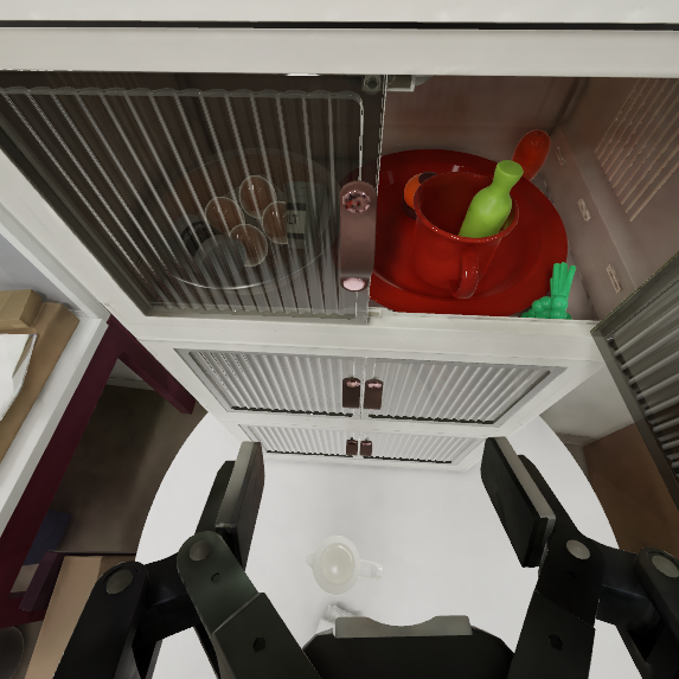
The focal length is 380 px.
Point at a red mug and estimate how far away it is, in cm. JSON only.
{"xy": [444, 206], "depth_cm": 38.7}
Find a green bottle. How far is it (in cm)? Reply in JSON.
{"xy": [487, 215], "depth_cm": 31.7}
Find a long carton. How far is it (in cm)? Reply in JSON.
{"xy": [61, 320], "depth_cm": 93.2}
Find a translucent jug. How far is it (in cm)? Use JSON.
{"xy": [325, 563], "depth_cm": 69.9}
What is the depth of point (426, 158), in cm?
47.4
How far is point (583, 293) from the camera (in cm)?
38.1
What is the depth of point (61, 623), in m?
0.798
